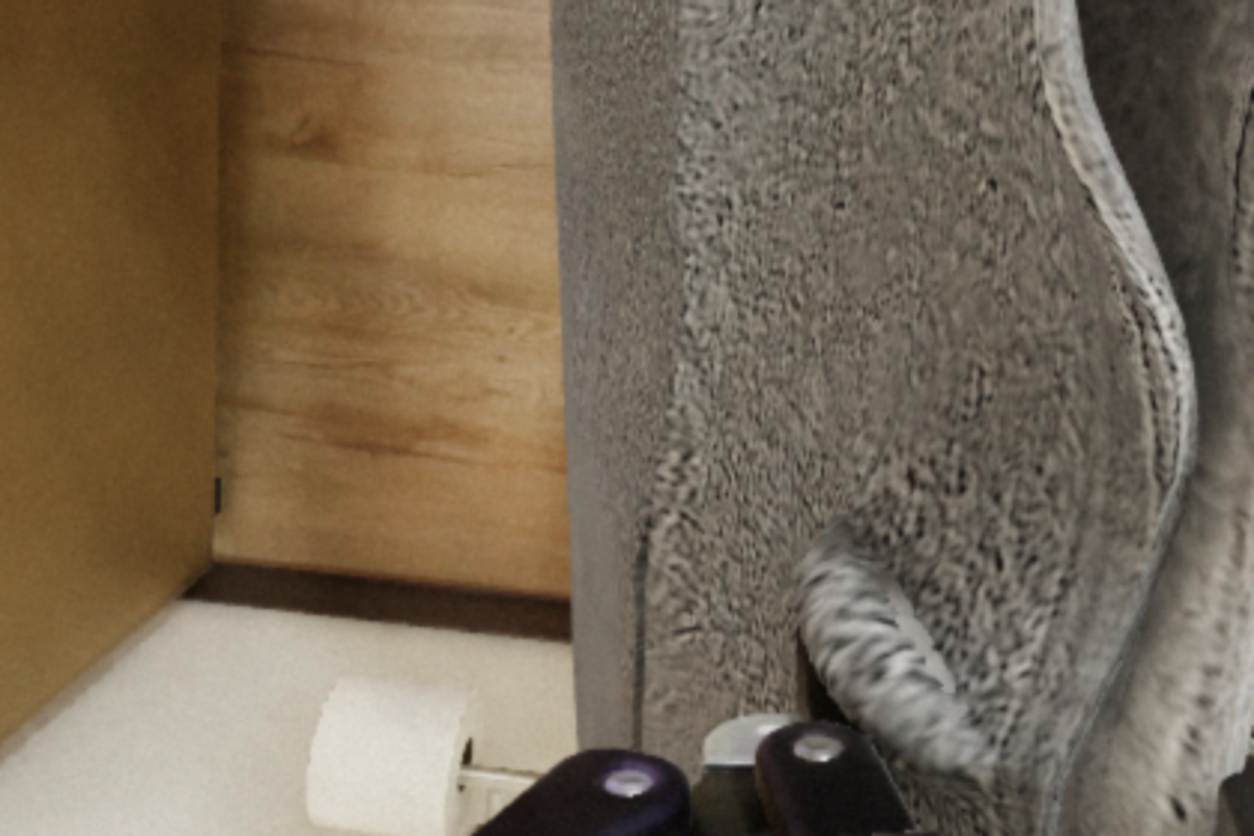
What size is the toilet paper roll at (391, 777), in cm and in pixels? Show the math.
Actual span: about 11.6 cm
Edge pixels: (383, 835), (405, 678)
Span in the image = sqrt((405 - 383)^2 + (835 - 678)^2) = 159 px
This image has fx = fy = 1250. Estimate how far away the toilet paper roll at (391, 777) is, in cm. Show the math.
Depth = focal length * actual span / span in the image = 1250 * 11.6 / 159 = 91.2 cm
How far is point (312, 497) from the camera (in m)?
1.427
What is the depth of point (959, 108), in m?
0.138
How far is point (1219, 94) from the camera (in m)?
0.113
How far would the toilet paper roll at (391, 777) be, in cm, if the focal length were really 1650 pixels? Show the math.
Depth = focal length * actual span / span in the image = 1650 * 11.6 / 159 = 120.4 cm
